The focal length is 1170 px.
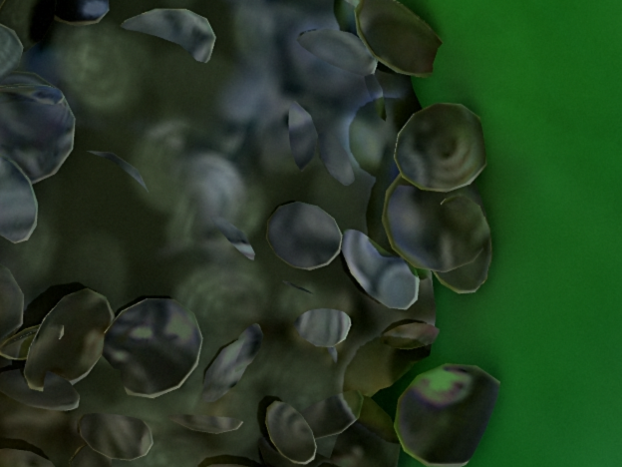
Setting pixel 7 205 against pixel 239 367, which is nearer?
pixel 7 205

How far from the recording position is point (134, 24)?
0.266m

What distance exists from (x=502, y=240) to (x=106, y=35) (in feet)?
0.331

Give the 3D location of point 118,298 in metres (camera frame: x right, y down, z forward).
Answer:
(-0.044, 0.015, 0.268)

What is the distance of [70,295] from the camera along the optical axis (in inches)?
9.99

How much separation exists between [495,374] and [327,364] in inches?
1.62

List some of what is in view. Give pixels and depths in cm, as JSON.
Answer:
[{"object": "dark disc", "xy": [155, 328], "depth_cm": 26.9}]

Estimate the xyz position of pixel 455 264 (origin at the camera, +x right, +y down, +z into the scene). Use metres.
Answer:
(0.033, 0.007, 0.273)

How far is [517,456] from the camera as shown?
0.858 ft

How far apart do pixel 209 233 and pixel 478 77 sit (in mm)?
70

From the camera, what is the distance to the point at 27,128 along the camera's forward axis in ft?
0.829

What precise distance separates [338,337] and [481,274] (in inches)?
1.47

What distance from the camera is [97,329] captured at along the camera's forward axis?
26.5 cm

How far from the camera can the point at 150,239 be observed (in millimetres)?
268

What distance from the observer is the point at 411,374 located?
301 millimetres

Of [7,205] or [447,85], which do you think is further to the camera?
[447,85]

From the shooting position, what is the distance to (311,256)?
0.281 m
